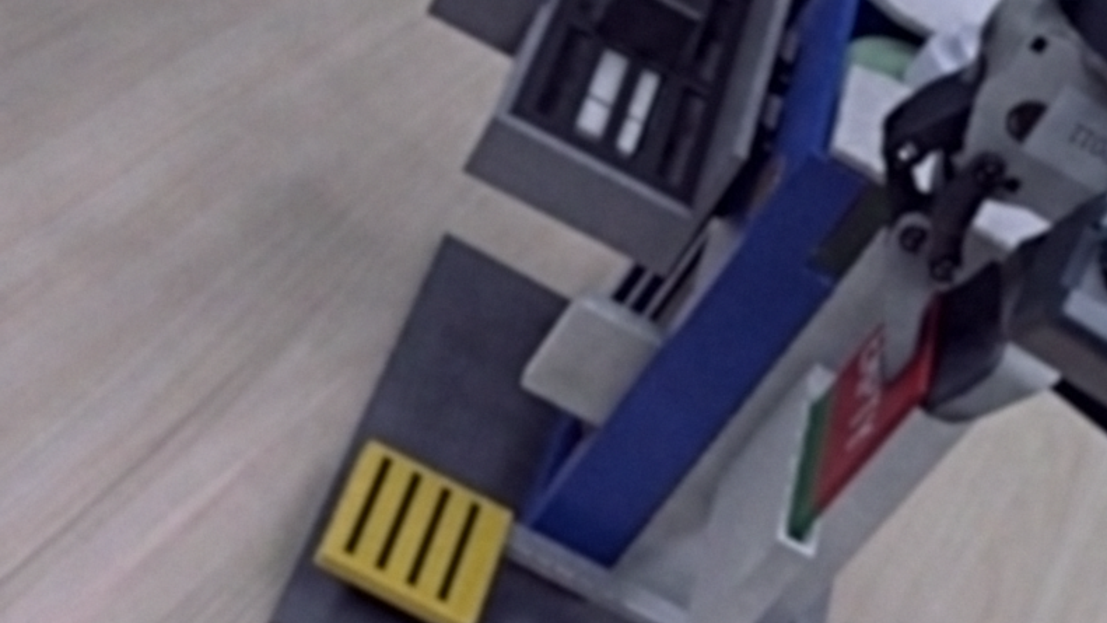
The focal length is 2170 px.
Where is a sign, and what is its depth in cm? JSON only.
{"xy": [858, 399], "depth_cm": 63.1}
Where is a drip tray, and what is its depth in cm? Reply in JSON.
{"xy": [637, 224], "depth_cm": 66.3}
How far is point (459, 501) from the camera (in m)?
0.720
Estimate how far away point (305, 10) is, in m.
0.922
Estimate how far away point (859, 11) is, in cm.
76.2
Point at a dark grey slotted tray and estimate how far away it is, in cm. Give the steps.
Position in the image: (643, 6)
Endpoints: (550, 19), (724, 95)
Size in pixels = sqrt((724 - 550)**2 + (95 - 19)**2) = 190 px
Real size ~ 6.3 cm
Depth = focal length * real size / size in pixels = 2170 * 6.3 / 190 = 72.0 cm
